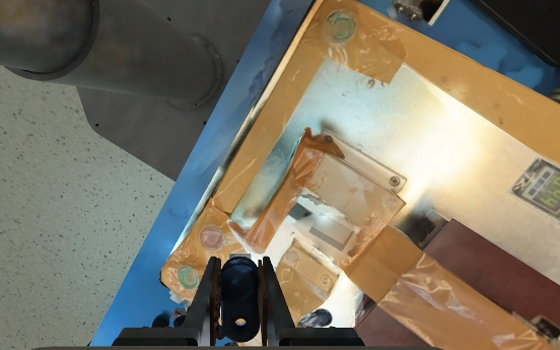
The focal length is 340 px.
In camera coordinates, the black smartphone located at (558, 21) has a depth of 0.407 m.
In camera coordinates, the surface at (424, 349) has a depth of 0.101 m.
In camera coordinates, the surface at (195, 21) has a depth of 0.902 m.
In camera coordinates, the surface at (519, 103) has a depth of 0.284 m.
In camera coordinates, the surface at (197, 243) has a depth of 0.345 m.
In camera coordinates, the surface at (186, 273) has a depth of 0.336 m.
